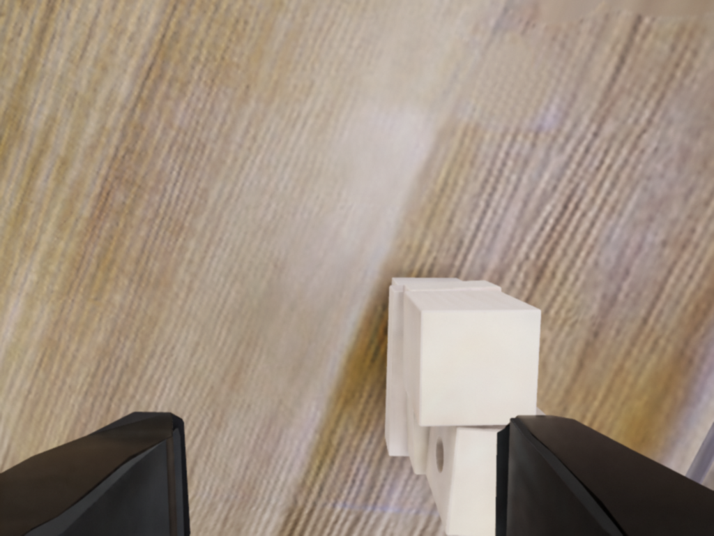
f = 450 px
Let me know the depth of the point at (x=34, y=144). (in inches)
It's roughly 7.6 inches from the lens.
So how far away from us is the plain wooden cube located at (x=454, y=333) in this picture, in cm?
11.0 centimeters, roughly.
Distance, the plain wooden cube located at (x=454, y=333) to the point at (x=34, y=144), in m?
roughly 0.194 meters
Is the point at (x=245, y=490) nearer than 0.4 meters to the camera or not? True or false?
true
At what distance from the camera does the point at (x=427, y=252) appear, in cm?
Estimated at 20.1 centimeters.
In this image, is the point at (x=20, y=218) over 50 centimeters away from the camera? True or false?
false
